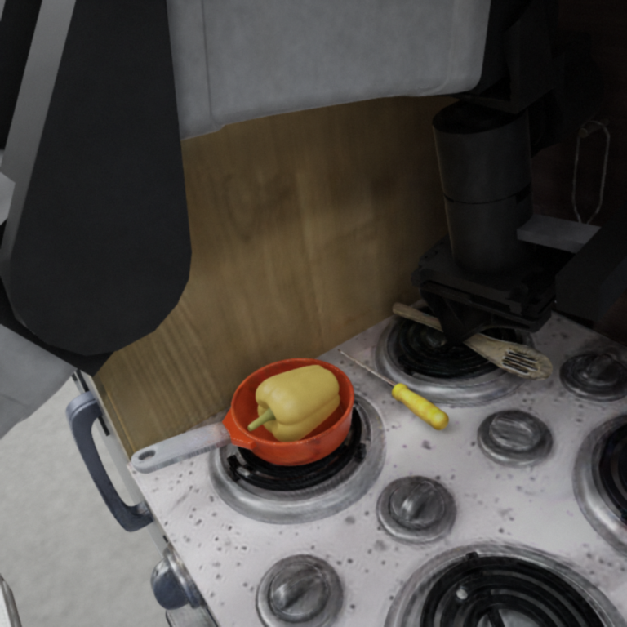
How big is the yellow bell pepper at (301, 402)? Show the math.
Real span ≈ 6.2 cm
Edge pixels: (258, 417), (338, 390)
Apparent span = √((338 - 258)² + (417 - 390)²) = 84 px
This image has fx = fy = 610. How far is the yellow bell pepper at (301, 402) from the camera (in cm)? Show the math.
Depth = focal length × real span / apparent span = 610 × 6.2 / 84 = 45.0 cm
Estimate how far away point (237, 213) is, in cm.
44.3
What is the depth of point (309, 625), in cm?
35.3
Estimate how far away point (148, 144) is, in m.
0.196
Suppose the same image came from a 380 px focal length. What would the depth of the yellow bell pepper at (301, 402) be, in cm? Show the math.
Depth = focal length × real span / apparent span = 380 × 6.2 / 84 = 28.0 cm
